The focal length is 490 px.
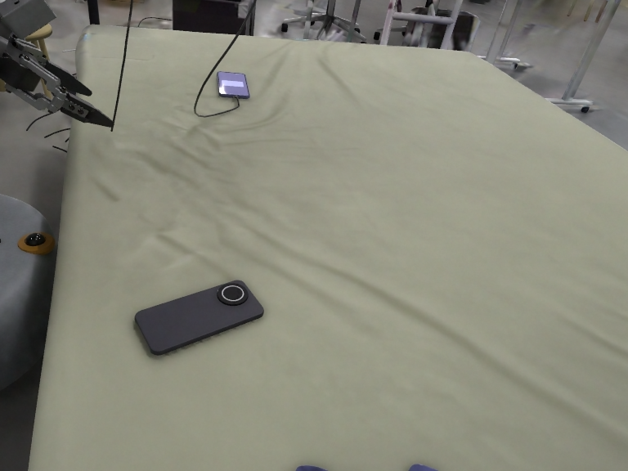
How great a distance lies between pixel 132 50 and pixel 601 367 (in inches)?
56.47

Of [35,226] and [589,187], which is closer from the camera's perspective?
[35,226]

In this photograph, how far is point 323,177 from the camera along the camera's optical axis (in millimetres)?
1052

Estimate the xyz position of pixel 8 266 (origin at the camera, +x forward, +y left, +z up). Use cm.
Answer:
(99.4, 61.6, -6.4)

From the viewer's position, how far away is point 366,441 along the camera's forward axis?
575mm

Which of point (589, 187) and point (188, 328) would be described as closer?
point (188, 328)

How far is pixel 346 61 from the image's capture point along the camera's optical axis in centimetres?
171.2

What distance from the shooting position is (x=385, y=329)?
722 mm

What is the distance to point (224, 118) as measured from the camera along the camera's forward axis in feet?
3.96

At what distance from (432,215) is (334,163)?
10.01 inches

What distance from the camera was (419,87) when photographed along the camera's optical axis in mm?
1618

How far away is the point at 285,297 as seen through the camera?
2.439 feet

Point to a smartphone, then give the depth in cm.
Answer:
(230, 87), 134.2 cm

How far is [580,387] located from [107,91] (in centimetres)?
118.9

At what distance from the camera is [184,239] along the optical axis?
2.682ft

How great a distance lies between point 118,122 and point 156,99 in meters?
0.16

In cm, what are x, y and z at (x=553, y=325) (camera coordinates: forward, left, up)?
(78.5, -38.1, -14.4)

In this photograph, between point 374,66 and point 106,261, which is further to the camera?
point 374,66
